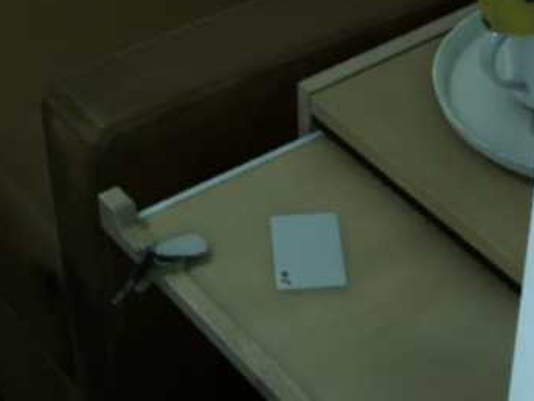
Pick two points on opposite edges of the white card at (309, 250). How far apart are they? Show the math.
Real span ≈ 5.4 cm
Opposite edges: (273, 254), (341, 248)
Apparent span = sqrt((341 - 273)^2 + (254 - 248)^2) = 68 px
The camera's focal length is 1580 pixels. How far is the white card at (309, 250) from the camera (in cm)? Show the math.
Distance = focal length * real span / apparent span = 1580 * 5.4 / 68 = 125.5 cm
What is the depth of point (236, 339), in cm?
117.6
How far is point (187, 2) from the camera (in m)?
1.94
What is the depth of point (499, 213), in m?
1.22
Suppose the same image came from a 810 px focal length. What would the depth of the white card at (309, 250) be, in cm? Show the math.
Distance = focal length * real span / apparent span = 810 * 5.4 / 68 = 64.3 cm
